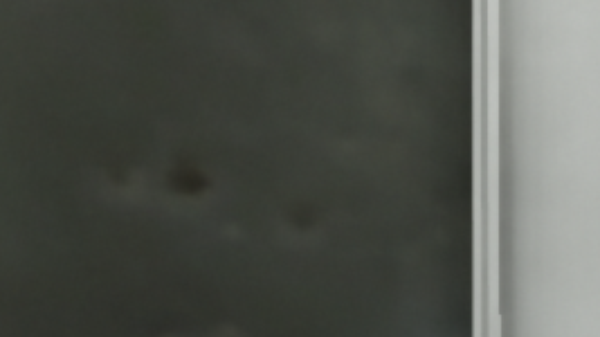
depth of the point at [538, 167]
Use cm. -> around 11.4 centimetres
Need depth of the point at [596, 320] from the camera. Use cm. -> around 11.3 centimetres
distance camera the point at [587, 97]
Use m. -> around 0.114 metres
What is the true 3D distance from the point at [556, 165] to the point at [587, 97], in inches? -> around 0.5 inches
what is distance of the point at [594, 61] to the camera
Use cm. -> around 11.4 centimetres
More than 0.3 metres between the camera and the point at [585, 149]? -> no
